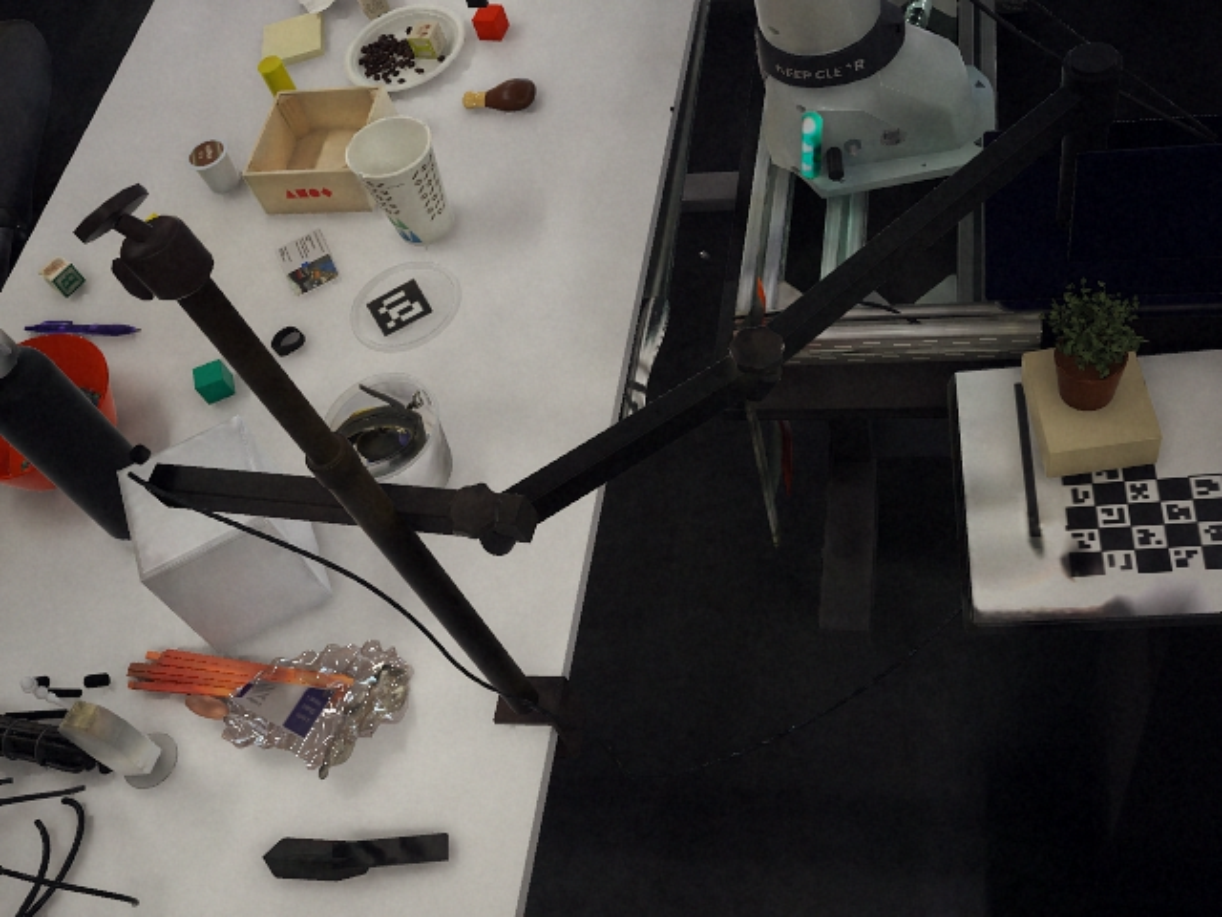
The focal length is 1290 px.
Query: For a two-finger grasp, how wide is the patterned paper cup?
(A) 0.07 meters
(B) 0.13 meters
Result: (A) 0.07 meters
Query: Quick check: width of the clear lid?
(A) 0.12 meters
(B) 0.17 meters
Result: (A) 0.12 meters
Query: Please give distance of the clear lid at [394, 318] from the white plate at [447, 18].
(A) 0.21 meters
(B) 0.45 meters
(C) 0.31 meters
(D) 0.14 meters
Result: (B) 0.45 meters
